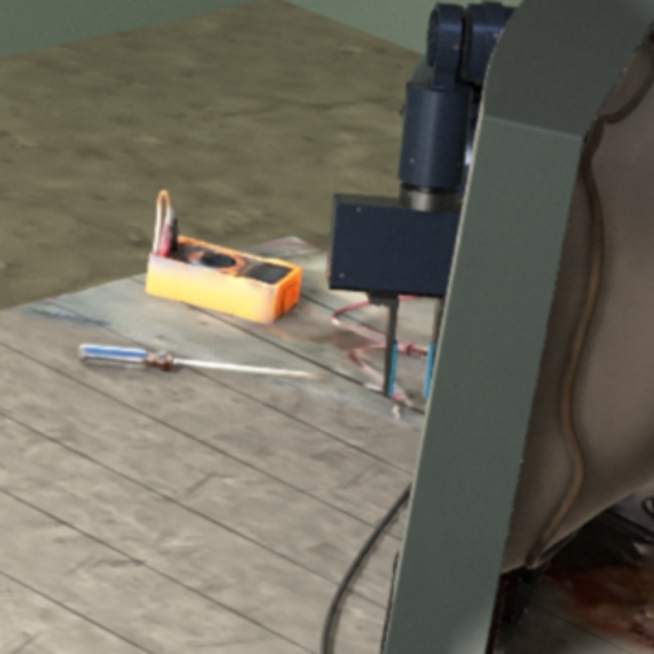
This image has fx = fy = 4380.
* **Distance (the orange multimeter located at (202, 287), the long screwdriver located at (113, 353)) (m):** 0.2
* **the picture tube tv located at (595, 100) observed depth (m):** 3.2
* **3D dist the picture tube tv located at (595, 100) to pixel (457, 148) (m):** 0.6
* **est. distance pixel (555, 429) to pixel (460, 8) (m):** 0.6
* **closer to camera (pixel (638, 19) vs the orange multimeter located at (202, 287)):** pixel (638, 19)
* **the long screwdriver located at (113, 353) camera distance (m):** 3.8
* **pixel (457, 148) depth (from camera) (m):** 3.7
